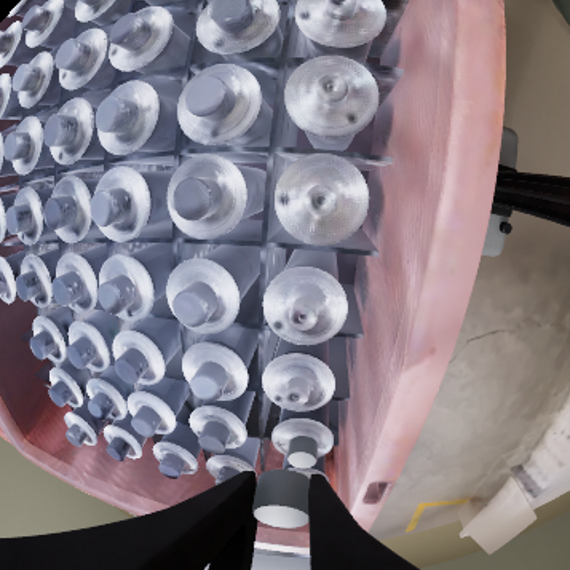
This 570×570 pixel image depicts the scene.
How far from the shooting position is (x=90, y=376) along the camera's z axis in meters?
0.17

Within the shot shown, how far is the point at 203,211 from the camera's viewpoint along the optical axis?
95 mm

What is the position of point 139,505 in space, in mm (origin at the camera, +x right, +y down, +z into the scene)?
(-104, 144, 143)

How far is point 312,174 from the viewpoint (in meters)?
0.10

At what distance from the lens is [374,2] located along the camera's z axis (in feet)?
0.23

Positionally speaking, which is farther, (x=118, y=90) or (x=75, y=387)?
(x=75, y=387)

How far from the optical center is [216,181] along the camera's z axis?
0.335 ft

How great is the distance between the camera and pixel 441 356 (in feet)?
0.23

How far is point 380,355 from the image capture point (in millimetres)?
101

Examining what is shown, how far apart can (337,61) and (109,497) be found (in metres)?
0.27

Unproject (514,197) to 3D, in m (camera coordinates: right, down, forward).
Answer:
(0.559, -0.233, 0.549)

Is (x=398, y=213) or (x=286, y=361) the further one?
(x=286, y=361)

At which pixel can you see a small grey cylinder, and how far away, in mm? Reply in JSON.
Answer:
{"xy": [285, 506], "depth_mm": 54}

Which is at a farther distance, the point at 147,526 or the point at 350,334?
the point at 350,334

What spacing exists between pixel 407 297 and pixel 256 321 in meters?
0.08

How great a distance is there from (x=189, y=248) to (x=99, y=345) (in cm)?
7.4

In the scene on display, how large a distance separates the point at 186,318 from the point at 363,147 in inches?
5.55

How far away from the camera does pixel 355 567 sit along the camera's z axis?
0.067 feet
